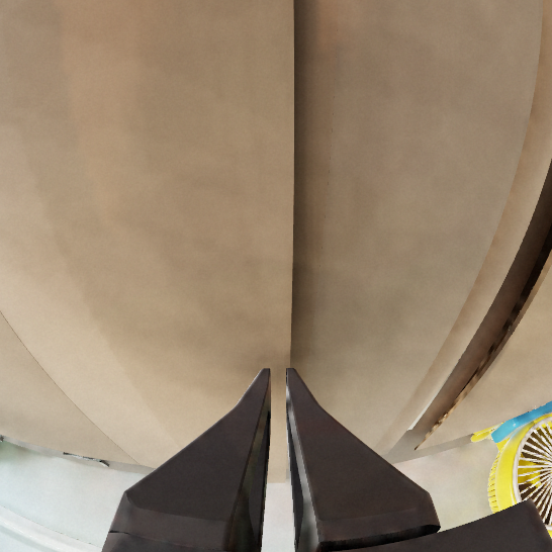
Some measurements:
When you look at this photo, can you tell me which of the two, pixel [421, 433] or pixel [192, 531], is positioned farther away from the camera that took it? Measured from the camera, the farther of pixel [421, 433] and pixel [192, 531] is pixel [421, 433].
When you look at this photo, can you tell me which of the two, pixel [303, 365] or pixel [214, 335], is positioned farther away from the camera that took it? Measured from the camera, the farther of pixel [303, 365] and pixel [214, 335] is pixel [303, 365].
When you look at this photo, can you tell me which of the two, pixel [451, 446] or pixel [202, 196], is positioned farther away from the camera that took it? Measured from the camera, the farther of pixel [451, 446] and pixel [202, 196] is pixel [451, 446].
How far from pixel [214, 335] is pixel [451, 446]? Straight-line distance, pixel [451, 446] to pixel [214, 335]: 56.1 cm.
What's the depth to pixel [24, 158]? Pixel [24, 158] appears at a camera distance of 6.2 cm.
